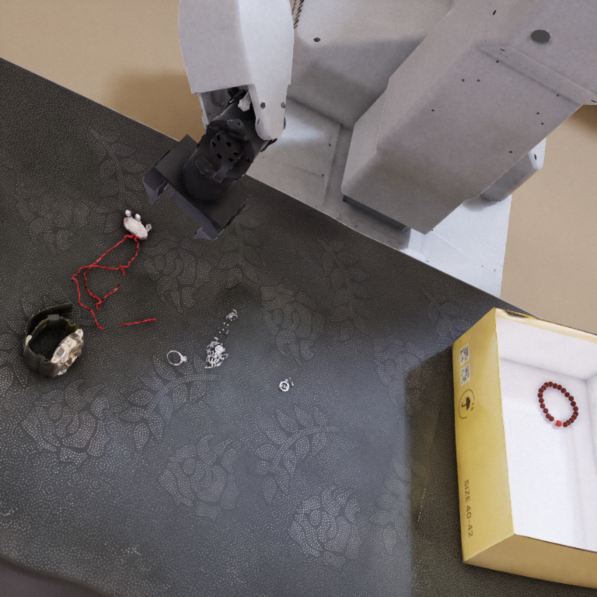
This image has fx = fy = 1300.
Looking at this photo, what's the depth of the wristwatch near (65, 348), in feet?
4.7ft

Tell me the distance from the viewpoint to the red bead bracelet near (574, 417). Use feet.
6.0ft

I'm trying to figure out how much farther back the surface at (422, 239) is than the surface at (54, 167). Any idea, in feet?
1.8ft

